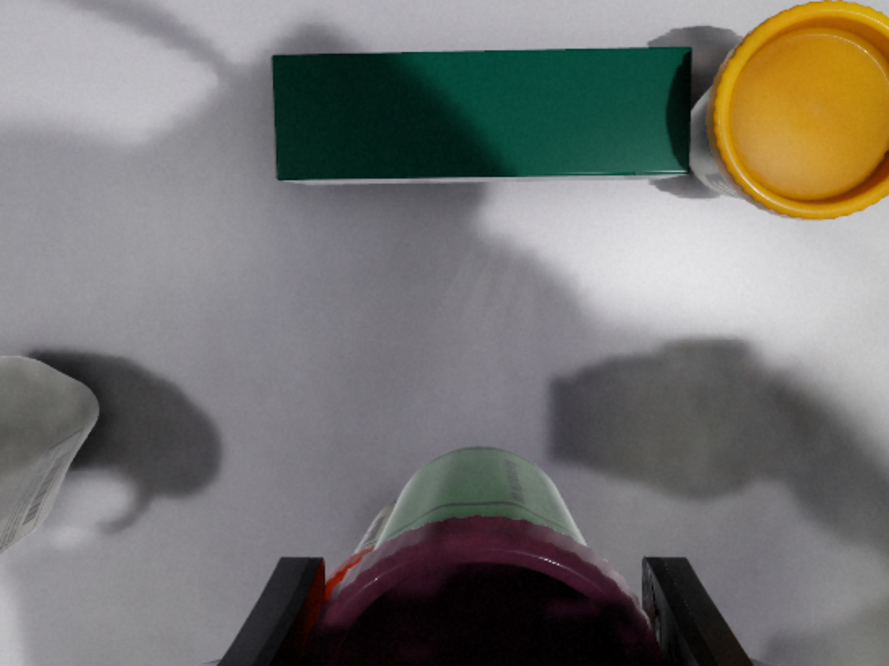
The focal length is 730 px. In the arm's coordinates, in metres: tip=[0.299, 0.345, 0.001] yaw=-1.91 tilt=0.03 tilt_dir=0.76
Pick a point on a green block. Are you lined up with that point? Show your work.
Green block: pixel (322, 121)
Spot straight below the gripper: (482, 530)
Error right in the image ~ -0.044 m
Error up in the image ~ 0.091 m
Image right, in the arm's axes = (cos(yaw), sin(yaw)) = (cos(-1.91), sin(-1.91)) = (-0.333, -0.943)
Image up, in the arm's axes = (-sin(yaw), cos(yaw)) = (0.943, -0.333)
Move = error right * image right + error up * image up = -0.044 * (-0.333, -0.943) + 0.091 * (0.943, -0.333) = (0.100, 0.011) m
Target = tip + move = (0.299, 0.345) + (0.100, 0.011) = (0.399, 0.356) m
Length of the move = sqrt(0.100**2 + 0.011**2) = 0.101 m
Lined up (within 0.02 m)? 0.101 >= 0.02, so no
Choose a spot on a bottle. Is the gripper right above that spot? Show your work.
Bottle: pixel (2, 444)
Spot straight below the gripper: (482, 530)
Error right in the image ~ -0.125 m
Error up in the image ~ 0.007 m
Image right, in the arm's axes = (cos(yaw), sin(yaw)) = (cos(-1.91), sin(-1.91)) = (-0.333, -0.943)
Image up, in the arm's axes = (-sin(yaw), cos(yaw)) = (0.943, -0.333)
Move = error right * image right + error up * image up = -0.125 * (-0.333, -0.943) + 0.007 * (0.943, -0.333) = (0.048, 0.116) m
Target = tip + move = (0.299, 0.345) + (0.048, 0.116) = (0.347, 0.461) m
Length of the move = sqrt(0.048**2 + 0.116**2) = 0.126 m
Lined up (within 0.02 m)? 0.126 >= 0.02, so no
